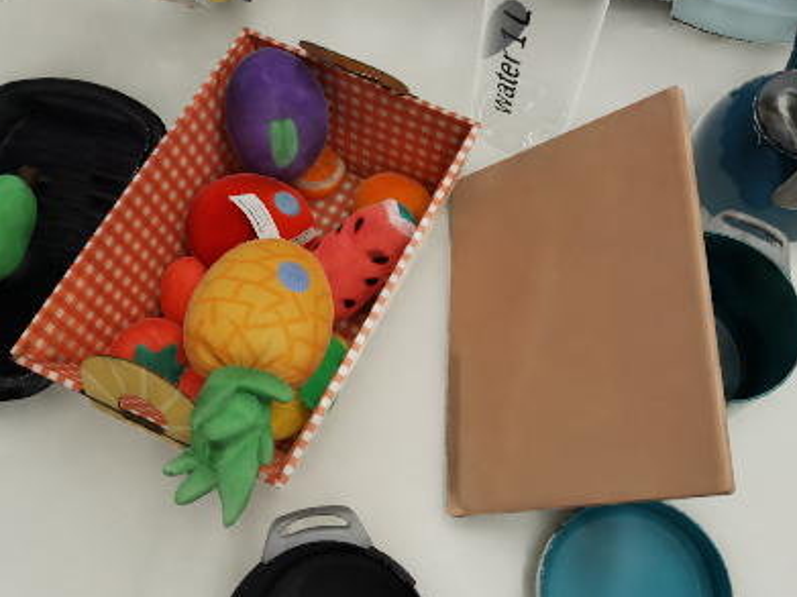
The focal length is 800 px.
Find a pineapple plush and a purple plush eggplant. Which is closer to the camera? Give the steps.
Pineapple plush: pixel (233, 320), depth ≈ 43.4 cm
Purple plush eggplant: pixel (272, 96), depth ≈ 50.8 cm
Compare the depths: 43.4 < 50.8
Closer to the camera: pineapple plush
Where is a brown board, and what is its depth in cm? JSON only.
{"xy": [577, 288], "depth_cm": 49.4}
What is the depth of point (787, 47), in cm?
65.1
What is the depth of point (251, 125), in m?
0.513
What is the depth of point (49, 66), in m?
0.658
